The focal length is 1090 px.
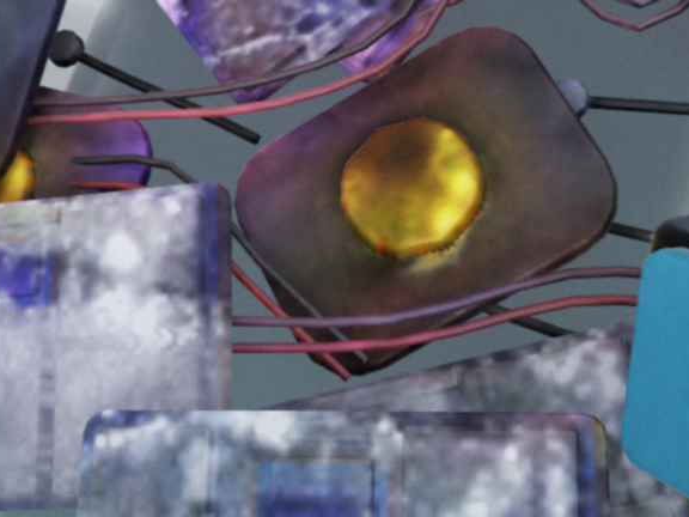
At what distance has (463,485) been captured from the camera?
5.01 inches

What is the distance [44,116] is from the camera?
16.2 cm

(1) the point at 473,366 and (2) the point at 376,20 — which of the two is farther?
(2) the point at 376,20

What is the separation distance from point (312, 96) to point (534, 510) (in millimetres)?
65

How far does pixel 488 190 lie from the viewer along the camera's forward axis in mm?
147

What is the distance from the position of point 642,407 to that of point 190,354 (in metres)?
0.061

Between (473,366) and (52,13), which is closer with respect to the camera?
(473,366)

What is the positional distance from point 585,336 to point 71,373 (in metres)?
0.067

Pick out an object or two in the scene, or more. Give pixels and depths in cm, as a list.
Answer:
- ball-headed rod [574, 93]: 15.3 cm

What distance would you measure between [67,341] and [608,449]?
72 mm

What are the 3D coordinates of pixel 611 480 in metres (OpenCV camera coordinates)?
(0.032, 0.026, 0.130)

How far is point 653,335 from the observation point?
100 millimetres

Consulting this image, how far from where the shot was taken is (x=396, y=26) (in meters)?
0.163

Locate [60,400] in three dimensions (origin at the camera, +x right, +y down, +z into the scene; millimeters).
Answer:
(-37, 19, 144)

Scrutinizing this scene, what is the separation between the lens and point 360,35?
163 millimetres

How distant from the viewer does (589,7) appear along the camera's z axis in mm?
156

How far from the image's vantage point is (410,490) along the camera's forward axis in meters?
0.128
